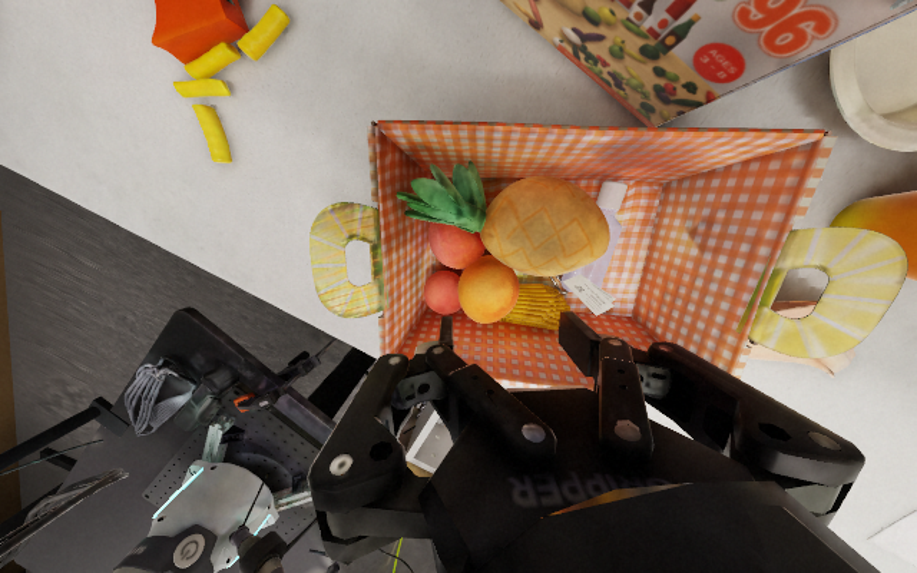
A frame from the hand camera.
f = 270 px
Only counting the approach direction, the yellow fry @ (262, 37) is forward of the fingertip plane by 14 cm.
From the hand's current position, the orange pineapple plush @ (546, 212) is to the right.
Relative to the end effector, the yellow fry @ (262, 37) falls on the left.
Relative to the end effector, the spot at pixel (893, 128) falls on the right.
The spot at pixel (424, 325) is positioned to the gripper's left.
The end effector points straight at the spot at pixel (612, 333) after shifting 12 cm right and 5 cm down.
